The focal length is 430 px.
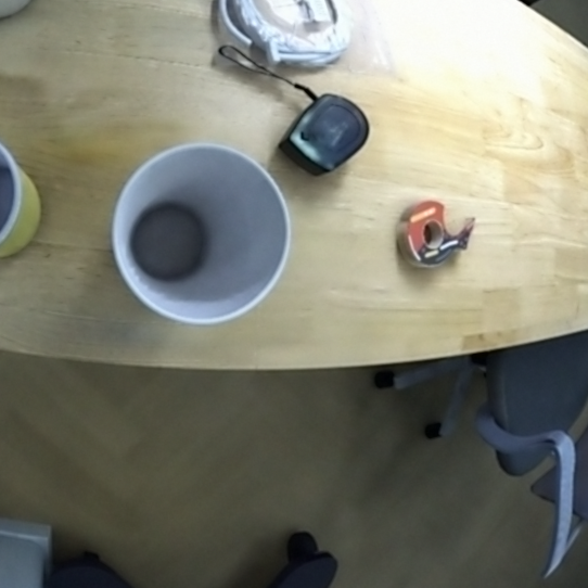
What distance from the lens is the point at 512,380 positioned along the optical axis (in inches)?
34.02

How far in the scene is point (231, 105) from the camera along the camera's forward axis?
1.068 ft

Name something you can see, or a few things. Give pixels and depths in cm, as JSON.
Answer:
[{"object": "office chair", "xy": [527, 388], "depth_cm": 89.8}]

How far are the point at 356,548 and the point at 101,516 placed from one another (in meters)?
0.843

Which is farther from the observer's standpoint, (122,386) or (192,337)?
(122,386)

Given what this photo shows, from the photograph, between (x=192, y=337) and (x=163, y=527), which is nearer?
(x=192, y=337)

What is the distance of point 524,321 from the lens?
0.501 metres

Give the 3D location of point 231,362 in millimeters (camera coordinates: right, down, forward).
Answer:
(-49, 57, 342)

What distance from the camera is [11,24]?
0.239 meters

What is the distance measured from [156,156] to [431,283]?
32.5cm

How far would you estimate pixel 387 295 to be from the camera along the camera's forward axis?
15.82 inches

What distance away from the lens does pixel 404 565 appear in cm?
143.3

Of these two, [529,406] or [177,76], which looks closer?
[177,76]

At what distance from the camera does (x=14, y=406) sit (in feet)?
2.827

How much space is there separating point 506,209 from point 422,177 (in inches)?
5.68

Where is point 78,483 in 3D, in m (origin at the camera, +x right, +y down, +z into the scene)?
(-0.515, 0.522, 0.939)

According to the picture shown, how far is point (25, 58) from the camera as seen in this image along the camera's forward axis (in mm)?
250

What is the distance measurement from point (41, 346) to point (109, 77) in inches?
8.68
